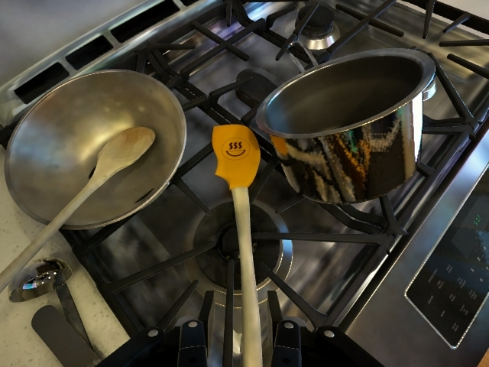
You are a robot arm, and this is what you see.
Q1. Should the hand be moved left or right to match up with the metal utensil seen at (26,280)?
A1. left

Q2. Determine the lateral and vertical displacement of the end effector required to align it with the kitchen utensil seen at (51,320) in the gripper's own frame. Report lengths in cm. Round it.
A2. left 22 cm, then down 8 cm

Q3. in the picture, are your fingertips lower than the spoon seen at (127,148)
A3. yes

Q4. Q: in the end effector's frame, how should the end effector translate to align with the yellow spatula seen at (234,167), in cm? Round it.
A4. left 1 cm, then up 10 cm

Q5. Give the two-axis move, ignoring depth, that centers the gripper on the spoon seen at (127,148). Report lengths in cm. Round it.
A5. left 15 cm, then up 13 cm

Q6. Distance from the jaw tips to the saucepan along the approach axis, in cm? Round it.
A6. about 19 cm

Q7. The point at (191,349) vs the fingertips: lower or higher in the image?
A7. lower

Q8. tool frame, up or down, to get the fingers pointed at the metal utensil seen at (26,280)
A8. down

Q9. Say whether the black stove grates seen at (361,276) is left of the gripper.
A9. no

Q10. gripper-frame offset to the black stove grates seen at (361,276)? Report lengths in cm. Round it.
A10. right 13 cm, then down 2 cm, then forward 9 cm

